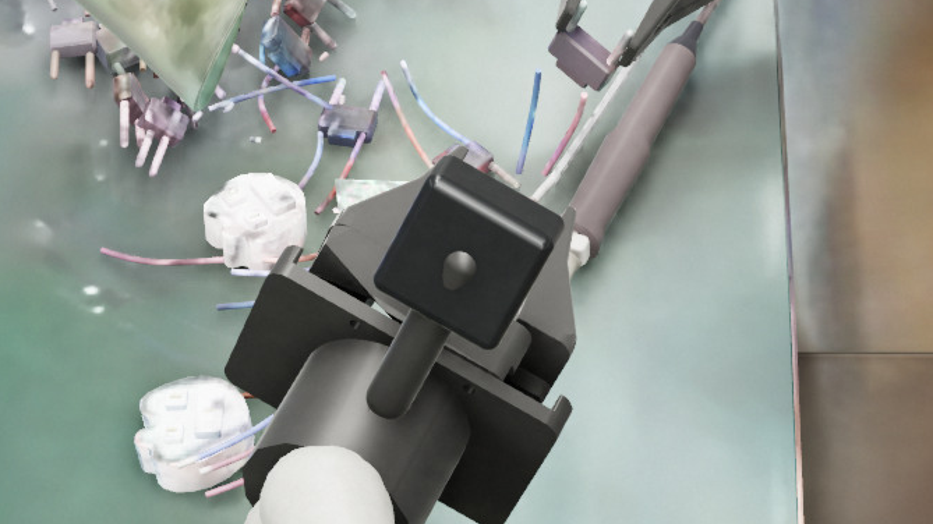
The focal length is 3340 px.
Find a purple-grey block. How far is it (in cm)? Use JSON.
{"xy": [586, 57], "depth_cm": 113.3}
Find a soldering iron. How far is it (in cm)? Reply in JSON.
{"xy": [631, 135], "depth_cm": 130.5}
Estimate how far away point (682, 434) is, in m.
1.23
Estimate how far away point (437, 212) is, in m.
0.96
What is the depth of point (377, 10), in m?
1.38
